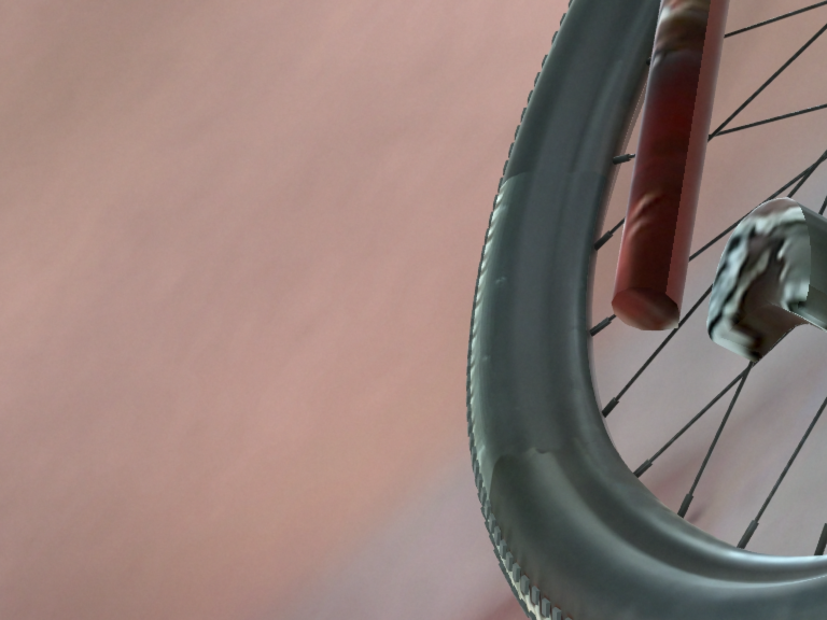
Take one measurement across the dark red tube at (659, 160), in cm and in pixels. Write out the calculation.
True size ≈ 3.1 cm
Edge pixels: (635, 157), (703, 168)
Size in the image = √((703 − 635)² + (168 − 157)²) = 69 px
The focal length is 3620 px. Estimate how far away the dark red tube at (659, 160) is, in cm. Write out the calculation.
Depth = focal length × true size ÷ size in the image = 3620 × 3.1 ÷ 69 = 162.6 cm
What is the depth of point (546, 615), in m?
1.536
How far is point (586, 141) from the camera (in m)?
1.763
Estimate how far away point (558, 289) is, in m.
1.703
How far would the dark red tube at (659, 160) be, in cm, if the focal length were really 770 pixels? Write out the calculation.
Depth = focal length × true size ÷ size in the image = 770 × 3.1 ÷ 69 = 34.6 cm
